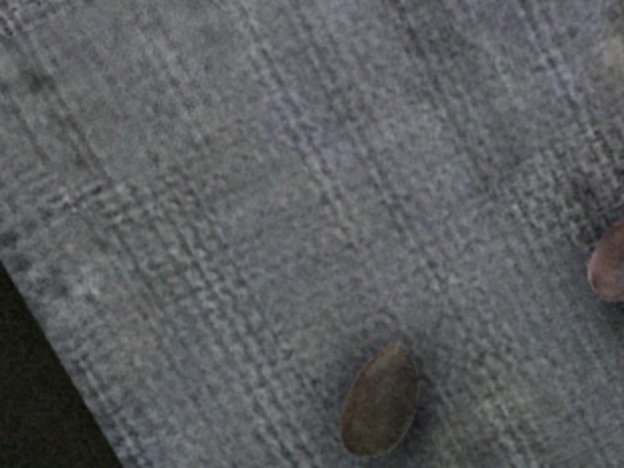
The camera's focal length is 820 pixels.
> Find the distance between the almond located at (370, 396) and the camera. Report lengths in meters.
0.126
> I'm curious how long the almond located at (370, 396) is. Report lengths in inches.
0.7
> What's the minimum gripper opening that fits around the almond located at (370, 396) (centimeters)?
1.0
